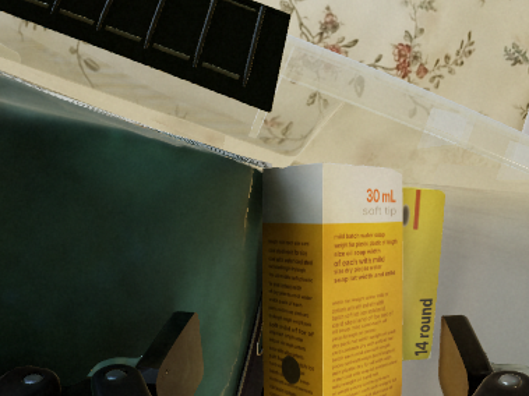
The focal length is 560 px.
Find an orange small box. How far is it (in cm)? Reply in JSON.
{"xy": [310, 289], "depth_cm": 20.9}
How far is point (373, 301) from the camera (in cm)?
22.3
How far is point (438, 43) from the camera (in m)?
0.389
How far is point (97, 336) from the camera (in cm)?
13.3
